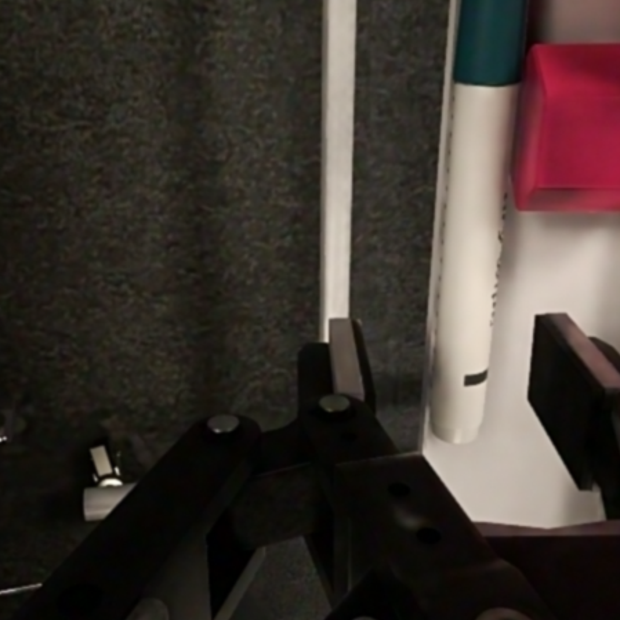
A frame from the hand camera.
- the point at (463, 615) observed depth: 7.4 centimetres
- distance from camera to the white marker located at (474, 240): 18.6 centimetres
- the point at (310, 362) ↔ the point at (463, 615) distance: 8.4 centimetres
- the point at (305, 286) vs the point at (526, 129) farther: The point at (305, 286)
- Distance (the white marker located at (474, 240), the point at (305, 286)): 73.5 centimetres
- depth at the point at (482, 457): 23.2 centimetres
